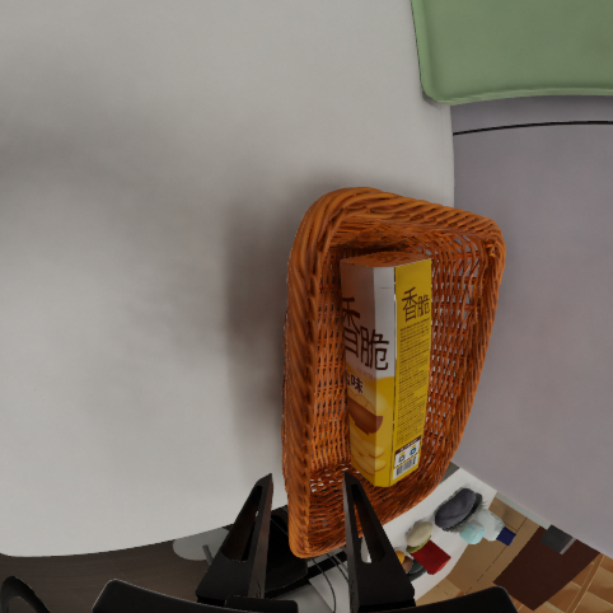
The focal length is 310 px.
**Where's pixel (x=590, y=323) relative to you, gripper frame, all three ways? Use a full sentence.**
Reaching pixel (x=590, y=323) means the fingers travel 24.8cm to the right, 4.8cm up and 8.0cm forward.

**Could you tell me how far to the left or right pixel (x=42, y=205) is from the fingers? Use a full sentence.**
Measured left/right from the fingertips, pixel (x=42, y=205) sits 16.7cm to the left.

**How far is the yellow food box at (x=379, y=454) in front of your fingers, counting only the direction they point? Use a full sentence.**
To be level with the yellow food box at (x=379, y=454), the gripper must still advance 10.2cm.

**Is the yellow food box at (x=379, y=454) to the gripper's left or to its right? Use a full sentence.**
To reach the yellow food box at (x=379, y=454), the hand has to go right.

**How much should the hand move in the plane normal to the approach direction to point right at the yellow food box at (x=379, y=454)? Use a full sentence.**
To line the gripper up with the yellow food box at (x=379, y=454) in its own frame, it should move 5.9cm to the right and 7.1cm down.

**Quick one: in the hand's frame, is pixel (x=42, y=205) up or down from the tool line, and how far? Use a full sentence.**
Aligning the fingers with pixel (x=42, y=205), as seen in the wrist camera, takes a vertical move of 13.9cm up.

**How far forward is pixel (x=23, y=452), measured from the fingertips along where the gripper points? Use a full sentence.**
To be level with pixel (x=23, y=452), the gripper must still advance 1.1cm.

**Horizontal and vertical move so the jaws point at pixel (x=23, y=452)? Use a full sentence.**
To center pixel (x=23, y=452) on the tool axis, the gripper moves 22.9cm to the left and 4.1cm down.

